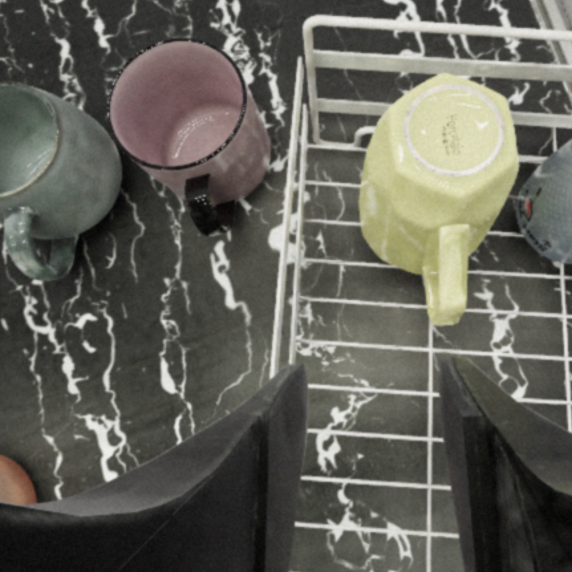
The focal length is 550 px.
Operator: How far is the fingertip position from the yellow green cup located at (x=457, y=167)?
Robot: 13.1 centimeters
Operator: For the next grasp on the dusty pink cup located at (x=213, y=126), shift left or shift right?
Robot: Left
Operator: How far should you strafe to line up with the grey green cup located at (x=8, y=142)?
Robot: 26.9 centimeters left
